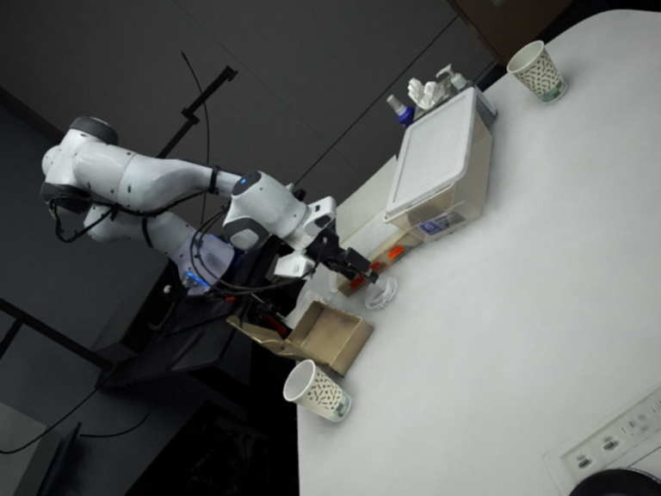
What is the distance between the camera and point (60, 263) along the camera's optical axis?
8.136ft

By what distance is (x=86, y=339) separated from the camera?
89.75 inches

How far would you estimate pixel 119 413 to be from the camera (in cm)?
213.9

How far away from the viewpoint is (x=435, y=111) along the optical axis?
1.325 m

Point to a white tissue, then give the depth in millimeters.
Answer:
(432, 94), 1353 millimeters

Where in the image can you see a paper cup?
(321, 396)

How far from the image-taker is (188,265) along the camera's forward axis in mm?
1581

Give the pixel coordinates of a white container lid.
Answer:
[429, 154]

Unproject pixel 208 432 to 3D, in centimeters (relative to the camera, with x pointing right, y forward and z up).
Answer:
(-44.7, 203.4, -67.8)

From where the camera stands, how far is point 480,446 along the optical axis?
31.02 inches

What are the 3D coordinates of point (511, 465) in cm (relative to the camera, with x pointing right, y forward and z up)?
(23.9, 73.2, -28.7)

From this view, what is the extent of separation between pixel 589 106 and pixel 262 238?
699 millimetres

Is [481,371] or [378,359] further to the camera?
[378,359]

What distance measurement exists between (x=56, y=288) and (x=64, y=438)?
71.1 centimetres

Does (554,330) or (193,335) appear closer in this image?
(554,330)

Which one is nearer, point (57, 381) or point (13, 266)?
point (57, 381)

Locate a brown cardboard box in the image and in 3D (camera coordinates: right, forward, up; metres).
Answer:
[331, 346], at (0.003, 1.259, -0.224)

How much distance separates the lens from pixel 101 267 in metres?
2.678

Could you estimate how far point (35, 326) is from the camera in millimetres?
1846

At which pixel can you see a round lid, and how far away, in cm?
[373,298], 121.9 cm

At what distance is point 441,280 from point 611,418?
1.554 feet

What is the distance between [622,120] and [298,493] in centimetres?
184.7
